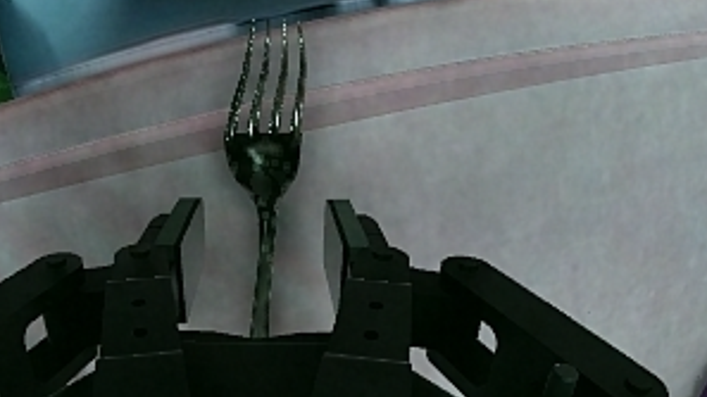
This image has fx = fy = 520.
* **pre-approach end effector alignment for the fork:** 1 millimeter right, 16 millimeters up
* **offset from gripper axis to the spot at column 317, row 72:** 19 millimeters right, 44 millimeters up
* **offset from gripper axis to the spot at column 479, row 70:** 76 millimeters right, 47 millimeters up
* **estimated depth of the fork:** 164 millimeters
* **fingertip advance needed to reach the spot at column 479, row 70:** 36 millimeters
